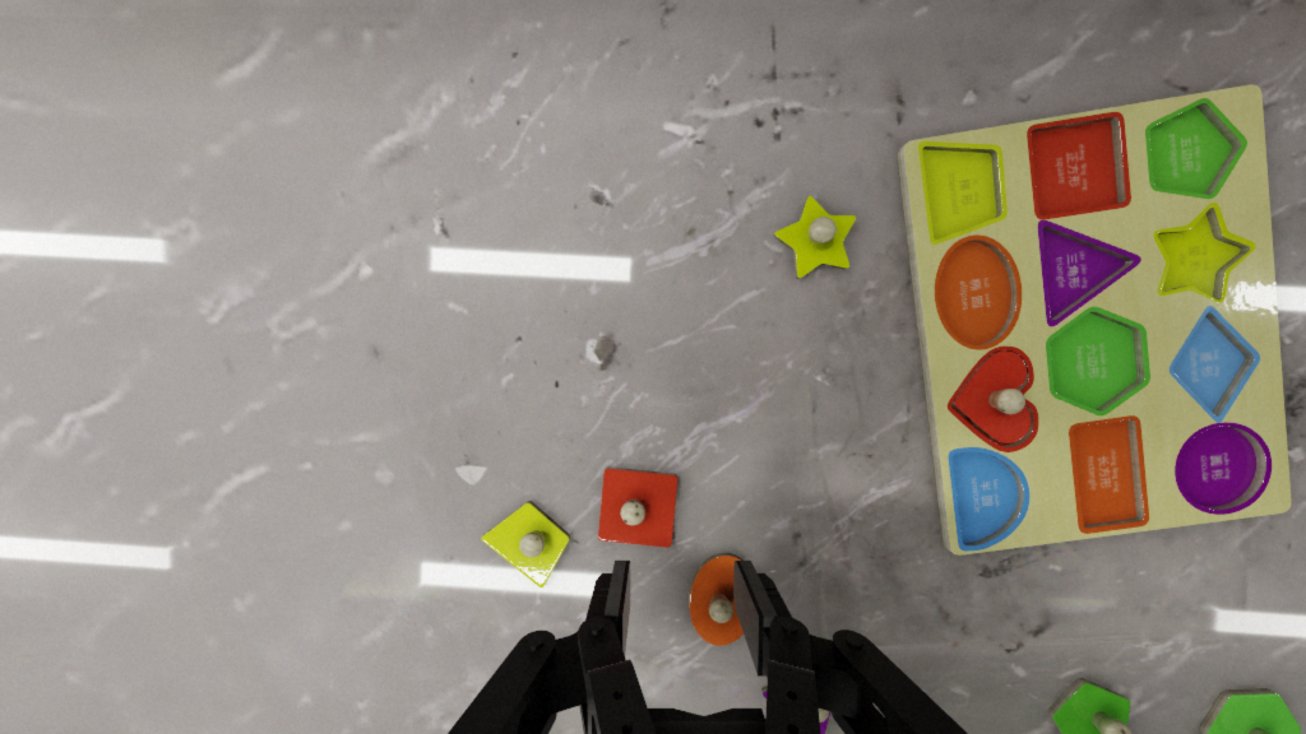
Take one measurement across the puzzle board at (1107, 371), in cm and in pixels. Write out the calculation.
Physical span ≈ 22.7 cm
Endpoints: (1077, 112), (1127, 533)
Span in pixels = √((1127 − 1077)² + (533 − 112)²) = 424 px
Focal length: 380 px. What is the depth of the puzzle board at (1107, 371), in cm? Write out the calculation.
Distance = focal length × physical span ÷ span in pixels = 380 × 22.7 ÷ 424 = 20.3 cm
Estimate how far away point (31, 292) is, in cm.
21.6
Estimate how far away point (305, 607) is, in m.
0.222
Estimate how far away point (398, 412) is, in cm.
21.5
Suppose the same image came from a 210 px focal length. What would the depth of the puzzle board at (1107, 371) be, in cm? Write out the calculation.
Distance = focal length × physical span ÷ span in pixels = 210 × 22.7 ÷ 424 = 11.2 cm
